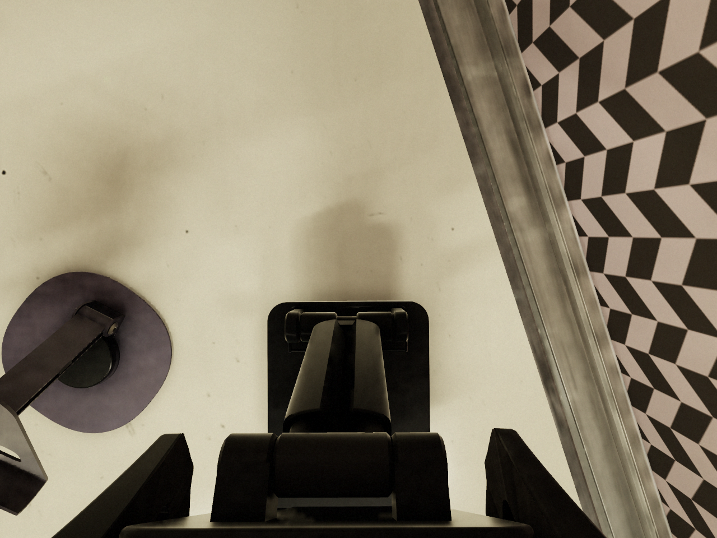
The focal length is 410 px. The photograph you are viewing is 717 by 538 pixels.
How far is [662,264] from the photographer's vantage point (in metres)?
0.21

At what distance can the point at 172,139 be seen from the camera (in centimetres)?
21.3

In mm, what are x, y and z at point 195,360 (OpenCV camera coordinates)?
(-89, 49, 224)

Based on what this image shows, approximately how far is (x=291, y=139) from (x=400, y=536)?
7.55 inches

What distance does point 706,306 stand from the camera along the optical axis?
0.20m

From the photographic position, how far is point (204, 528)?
0.06m

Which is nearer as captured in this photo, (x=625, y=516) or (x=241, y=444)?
(x=241, y=444)

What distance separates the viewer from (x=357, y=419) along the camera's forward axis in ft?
0.32

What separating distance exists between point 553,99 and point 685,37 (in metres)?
0.09

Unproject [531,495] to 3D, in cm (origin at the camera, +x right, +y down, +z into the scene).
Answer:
(3.1, 4.1, 7.4)

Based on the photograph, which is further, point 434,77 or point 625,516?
point 625,516

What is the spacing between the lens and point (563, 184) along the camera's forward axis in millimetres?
273

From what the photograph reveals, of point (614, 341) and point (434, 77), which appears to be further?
point (614, 341)

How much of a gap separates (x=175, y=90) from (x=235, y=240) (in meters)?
0.08

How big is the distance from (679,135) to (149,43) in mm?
252

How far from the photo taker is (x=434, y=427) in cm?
23.3

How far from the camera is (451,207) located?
8.74 inches
